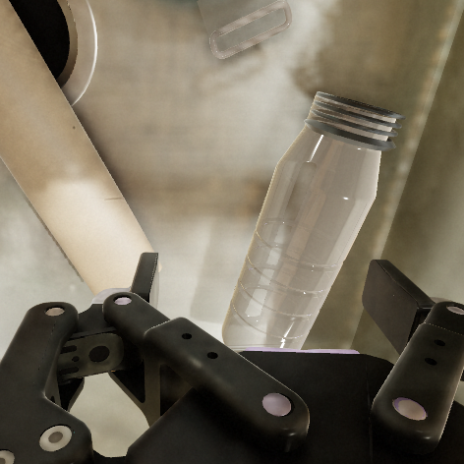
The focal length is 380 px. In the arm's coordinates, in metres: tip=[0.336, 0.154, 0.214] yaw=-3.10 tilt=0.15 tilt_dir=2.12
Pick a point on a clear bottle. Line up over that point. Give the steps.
Clear bottle: pixel (290, 226)
Going straight down, the gripper lands at: (222, 168)
Error right in the picture ≈ 0.038 m
Error up in the picture ≈ -0.019 m
Picture right, in the arm's axes = (cos(yaw), sin(yaw)) = (cos(-3.10), sin(-3.10)) = (-0.999, -0.042)
Picture up, in the arm's axes = (-sin(yaw), cos(yaw)) = (0.042, -0.999)
Move = error right · picture right + error up · picture up = 0.038 · (-0.999, -0.042) + (-0.019) · (0.042, -0.999) = (-0.039, 0.017) m
Target = tip + move = (0.336, 0.154) + (-0.039, 0.017) = (0.297, 0.171) m
Length of the move = √((-0.039)² + 0.017²) = 0.043 m
Lined up before moving (within 0.02 m)? 0.043 ≥ 0.02, so no
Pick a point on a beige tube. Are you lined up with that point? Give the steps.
Beige tube: pixel (38, 138)
Going straight down, the gripper lands at: (222, 168)
Error right in the picture ≈ -0.118 m
Error up in the picture ≈ 0.030 m
Picture right, in the arm's axes = (cos(yaw), sin(yaw)) = (cos(-3.10), sin(-3.10)) = (-0.999, -0.042)
Picture up, in the arm's axes = (-sin(yaw), cos(yaw)) = (0.042, -0.999)
Move = error right · picture right + error up · picture up = -0.118 · (-0.999, -0.042) + 0.030 · (0.042, -0.999) = (0.119, -0.025) m
Target = tip + move = (0.336, 0.154) + (0.119, -0.025) = (0.455, 0.129) m
Length of the move = √(0.119² + (-0.025)²) = 0.122 m
Lined up (within 0.02 m)? 0.122 ≥ 0.02, so no
